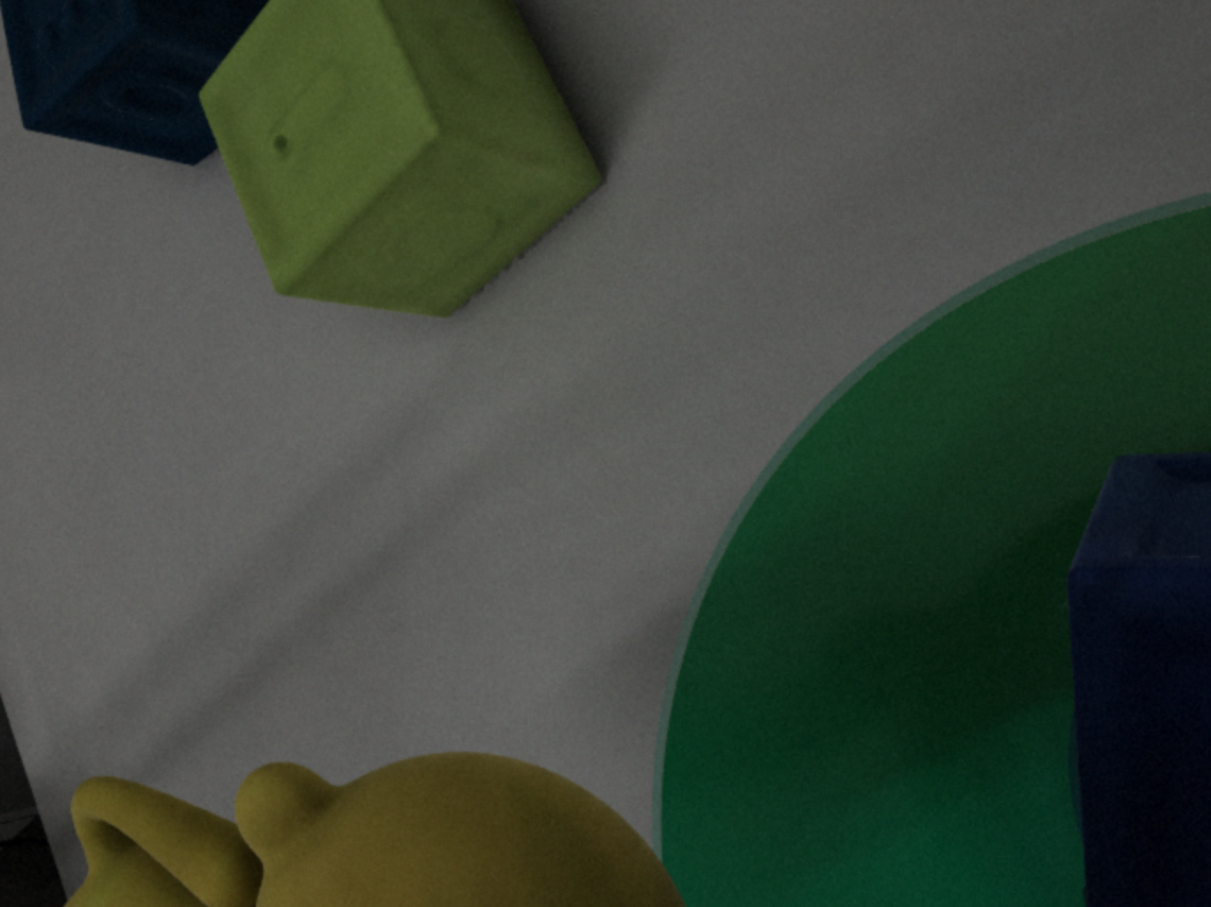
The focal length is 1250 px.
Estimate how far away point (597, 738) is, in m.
0.275
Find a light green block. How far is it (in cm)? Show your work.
Position in the image: (343, 103)
Edges: (268, 3), (503, 268)
Size in pixels = √((503 − 268)² + (268 − 3)²) = 354 px
Physical size ≈ 7.5 cm
Depth = focal length × physical size ÷ size in pixels = 1250 × 7.5 ÷ 354 = 26.5 cm
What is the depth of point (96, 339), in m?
0.402
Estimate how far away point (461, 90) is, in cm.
24.5
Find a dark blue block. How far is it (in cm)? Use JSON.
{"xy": [103, 13], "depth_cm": 30.3}
